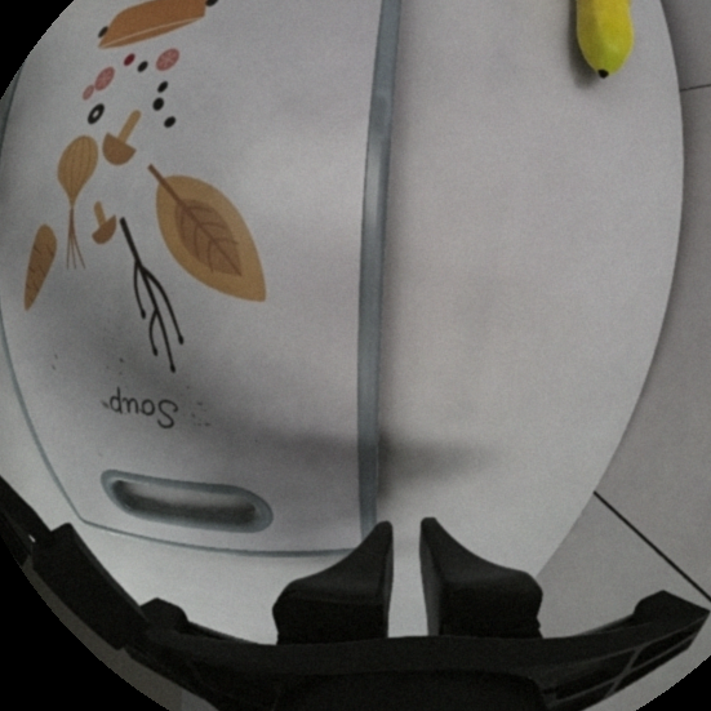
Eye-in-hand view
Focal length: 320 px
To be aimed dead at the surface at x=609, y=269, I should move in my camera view up.
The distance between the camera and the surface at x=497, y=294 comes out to 145 millimeters.
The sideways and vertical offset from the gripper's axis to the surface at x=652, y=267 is 175 millimeters right and 139 millimeters up.
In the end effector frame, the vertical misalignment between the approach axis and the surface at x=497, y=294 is 111 millimeters up.
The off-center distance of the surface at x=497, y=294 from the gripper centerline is 43 millimeters right.
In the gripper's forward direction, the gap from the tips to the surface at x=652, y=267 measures 40 millimeters.
